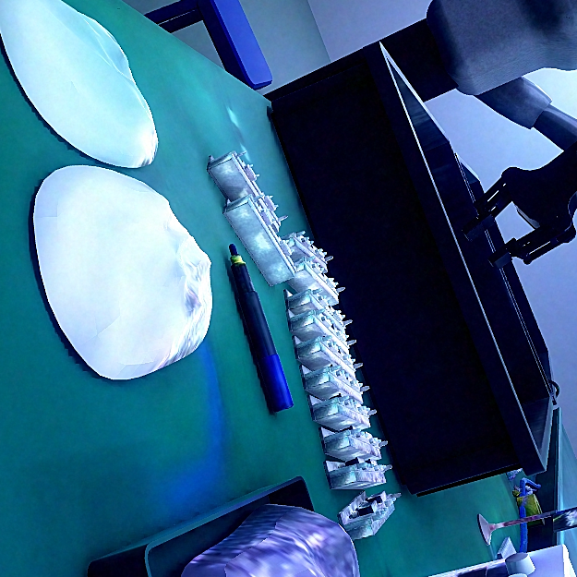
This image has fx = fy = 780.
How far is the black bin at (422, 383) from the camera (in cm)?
86.6
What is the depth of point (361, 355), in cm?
88.2
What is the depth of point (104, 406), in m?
0.410
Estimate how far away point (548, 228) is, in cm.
71.5
